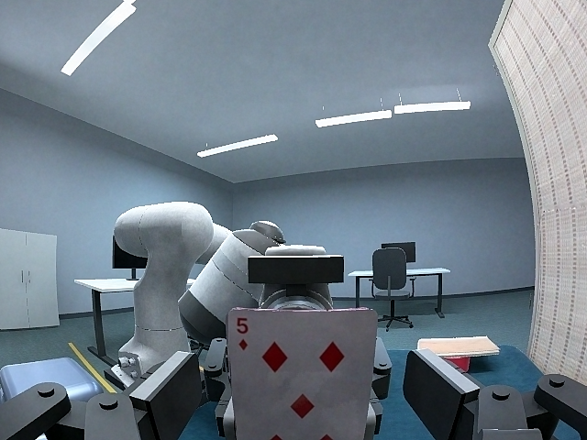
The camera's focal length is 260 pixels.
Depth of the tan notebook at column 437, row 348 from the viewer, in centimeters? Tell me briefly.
It's 51.7 centimeters away.
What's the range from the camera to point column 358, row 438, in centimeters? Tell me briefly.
8.7 centimeters.
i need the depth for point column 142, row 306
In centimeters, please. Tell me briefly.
About 41.5 centimeters.
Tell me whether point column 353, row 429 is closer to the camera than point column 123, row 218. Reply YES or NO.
YES.
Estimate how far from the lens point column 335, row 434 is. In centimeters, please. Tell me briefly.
8.7 centimeters from the camera.
